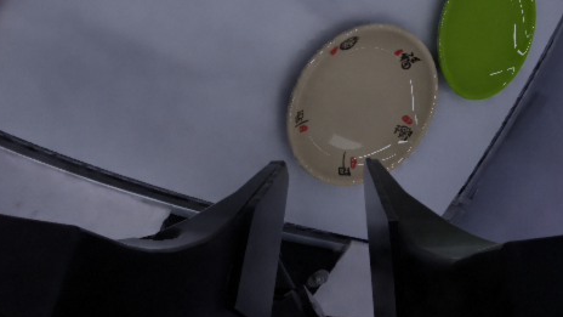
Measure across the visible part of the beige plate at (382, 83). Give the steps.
True size ≈ 15.1 cm
Opposite edges: (323, 182), (401, 26)
Size in the image = √((401 − 323)² + (182 − 26)²) = 174 px
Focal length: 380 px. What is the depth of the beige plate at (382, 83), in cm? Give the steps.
Distance from the camera = focal length × true size / size in the image = 380 × 15.1 / 174 = 33.0 cm
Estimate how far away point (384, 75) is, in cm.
34.1
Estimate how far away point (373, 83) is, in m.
0.34
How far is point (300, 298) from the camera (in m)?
0.28
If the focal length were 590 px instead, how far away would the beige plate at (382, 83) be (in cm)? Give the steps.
Distance from the camera = focal length × true size / size in the image = 590 × 15.1 / 174 = 51.2 cm
